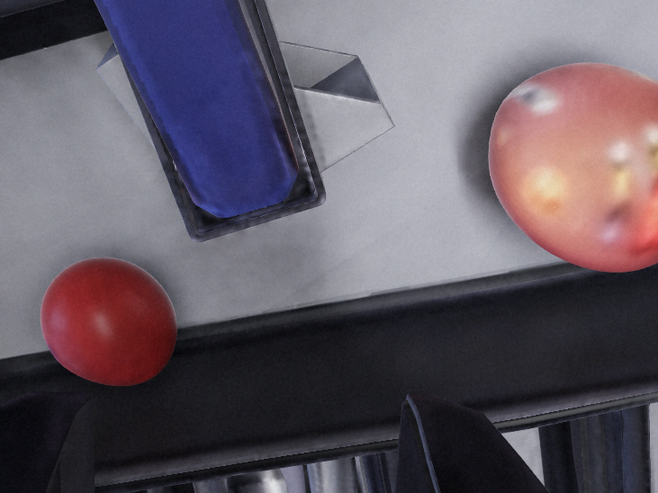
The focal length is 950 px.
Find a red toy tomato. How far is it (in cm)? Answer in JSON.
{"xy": [610, 201], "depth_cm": 18.1}
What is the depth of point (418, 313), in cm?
23.6
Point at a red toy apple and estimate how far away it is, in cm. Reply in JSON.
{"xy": [112, 312], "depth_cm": 20.7}
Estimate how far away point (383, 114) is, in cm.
17.6
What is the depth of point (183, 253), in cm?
23.3
